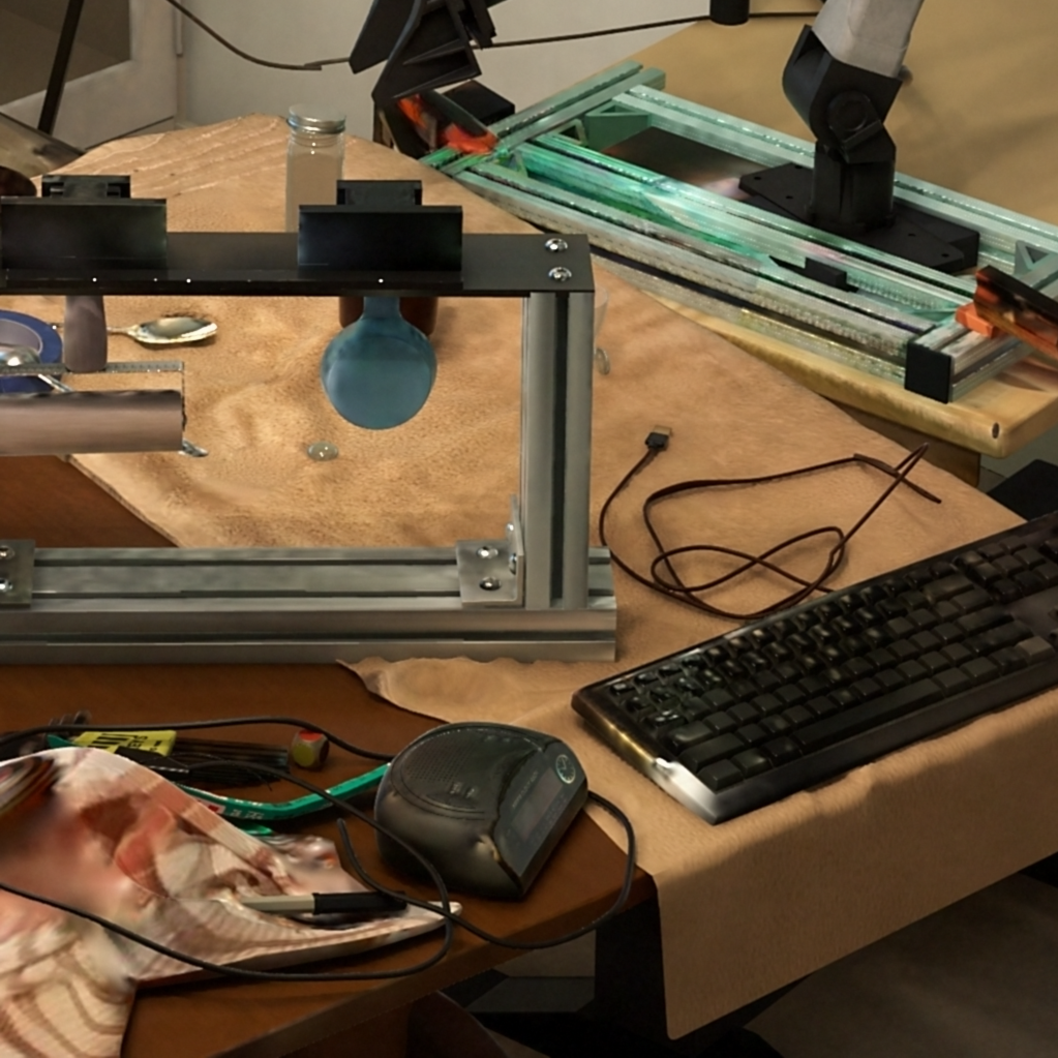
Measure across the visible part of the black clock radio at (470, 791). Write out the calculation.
Actual span ~ 10.9 cm
Endpoints: (404, 748), (555, 846)
Span in pixels = sqrt((555 - 404)**2 + (846 - 748)**2) = 180 px
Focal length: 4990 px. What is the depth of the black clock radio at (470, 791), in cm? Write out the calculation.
Depth = focal length * actual span / span in pixels = 4990 * 10.9 / 180 = 302.2 cm
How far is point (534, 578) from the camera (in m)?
3.139
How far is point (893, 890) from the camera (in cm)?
309.7
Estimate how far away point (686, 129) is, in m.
3.943
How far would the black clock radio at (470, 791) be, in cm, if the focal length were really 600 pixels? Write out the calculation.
Depth = focal length * actual span / span in pixels = 600 * 10.9 / 180 = 36.3 cm
